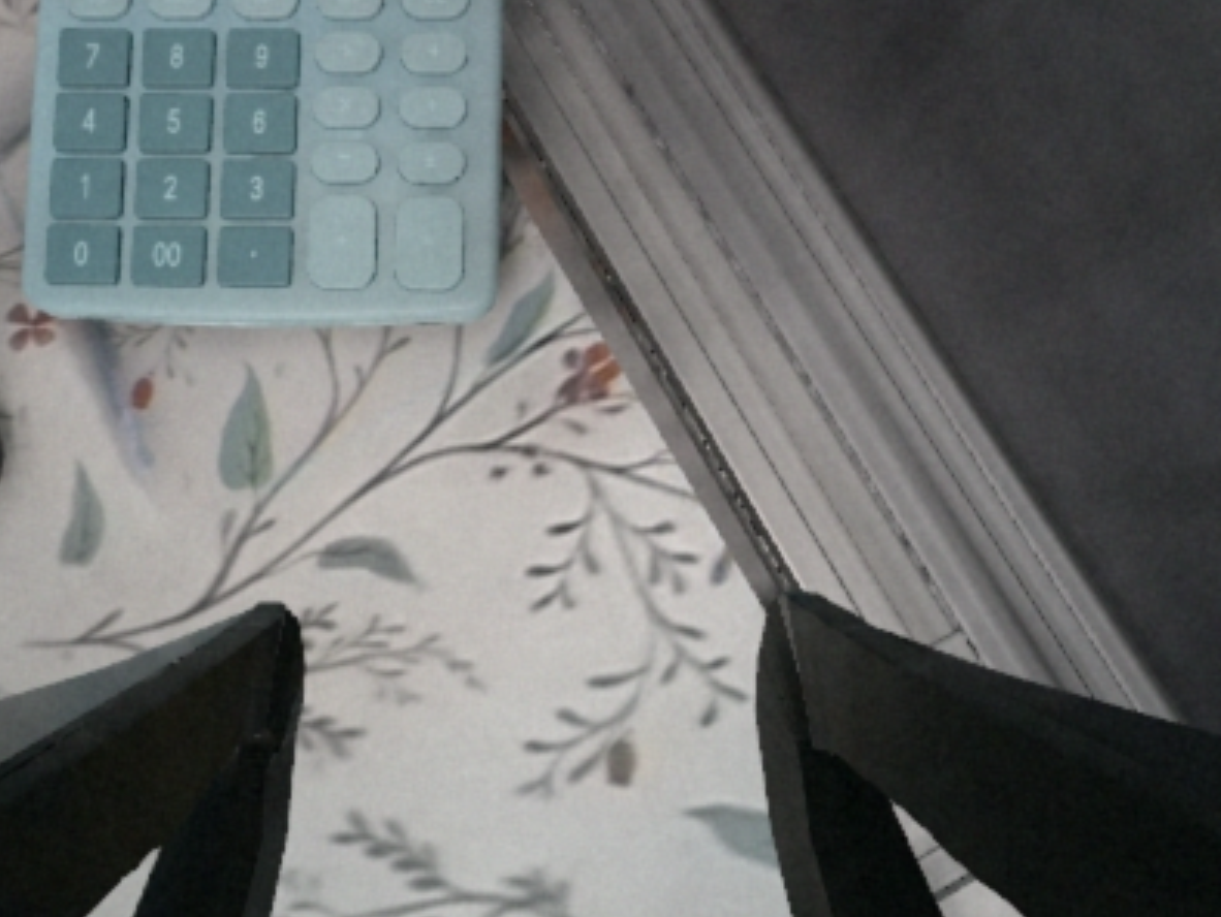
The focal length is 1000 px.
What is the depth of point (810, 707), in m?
0.083
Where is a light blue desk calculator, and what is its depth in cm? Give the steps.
Position in the image: (305, 20)
Endpoints: (37, 24), (501, 33)
Size in pixels = sqrt((501 - 37)^2 + (33 - 24)^2) = 464 px
Actual size ≈ 12.0 cm
Depth = focal length * actual size / size in pixels = 1000 * 12.0 / 464 = 25.9 cm
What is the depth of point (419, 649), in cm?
24.0
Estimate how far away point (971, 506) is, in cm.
29.0
